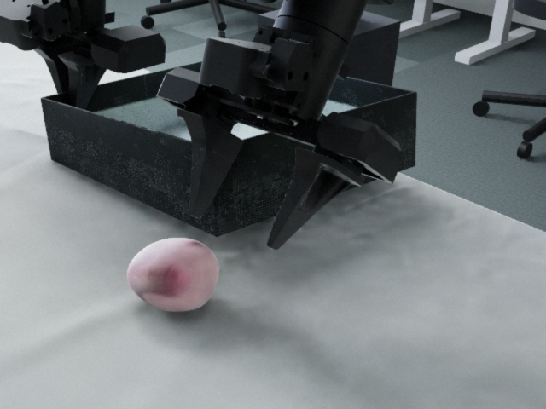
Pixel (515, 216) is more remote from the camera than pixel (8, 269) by 175 centimetres.
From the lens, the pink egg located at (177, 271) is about 61 centimetres away.
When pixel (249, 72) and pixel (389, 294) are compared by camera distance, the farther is pixel (389, 294).
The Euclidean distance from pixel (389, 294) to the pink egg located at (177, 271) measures 18 centimetres.
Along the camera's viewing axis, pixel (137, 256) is 63 centimetres out.
